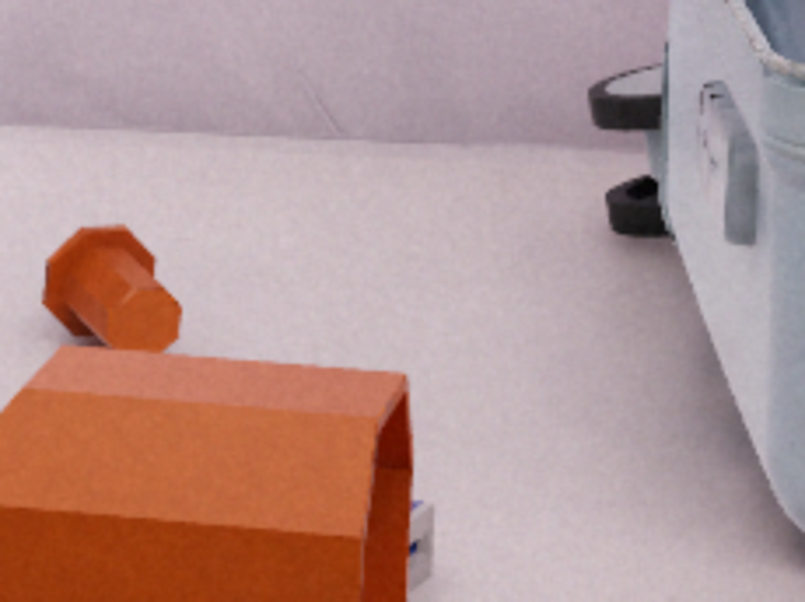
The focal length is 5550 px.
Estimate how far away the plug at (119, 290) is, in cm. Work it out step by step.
Real span ≈ 3.1 cm
Opposite edges: (75, 335), (153, 257)
Apparent span = √((153 - 75)² + (335 - 257)²) = 110 px
Depth = focal length · real span / apparent span = 5550 · 3.1 / 110 = 156.4 cm
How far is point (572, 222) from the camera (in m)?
1.748
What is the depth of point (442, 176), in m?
1.817
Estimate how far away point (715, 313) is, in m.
1.474
